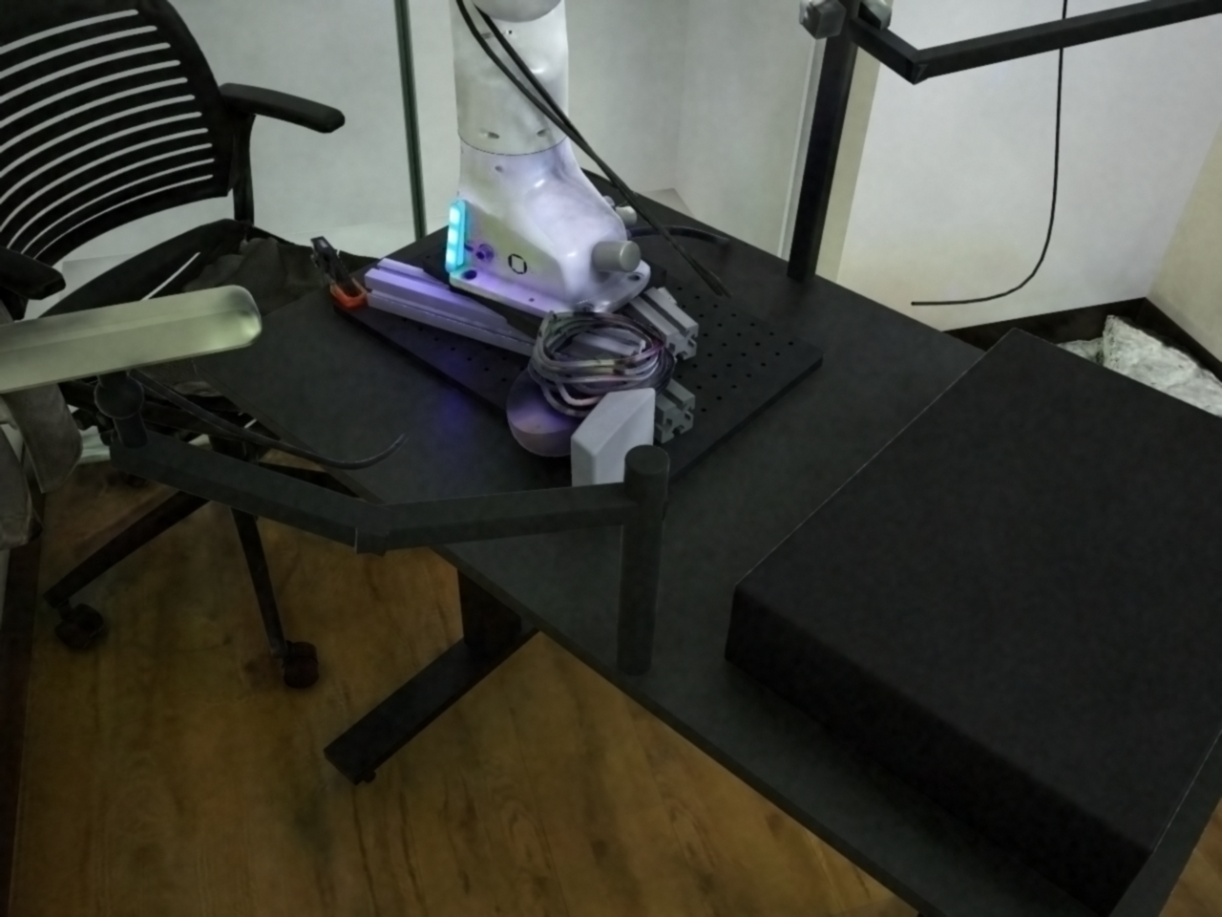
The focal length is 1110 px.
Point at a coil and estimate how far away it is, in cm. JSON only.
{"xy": [542, 361], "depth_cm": 101.0}
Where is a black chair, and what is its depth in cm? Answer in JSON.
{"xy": [21, 280], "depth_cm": 128.5}
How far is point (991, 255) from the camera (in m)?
2.274
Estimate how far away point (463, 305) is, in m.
1.147
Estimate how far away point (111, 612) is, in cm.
184.8
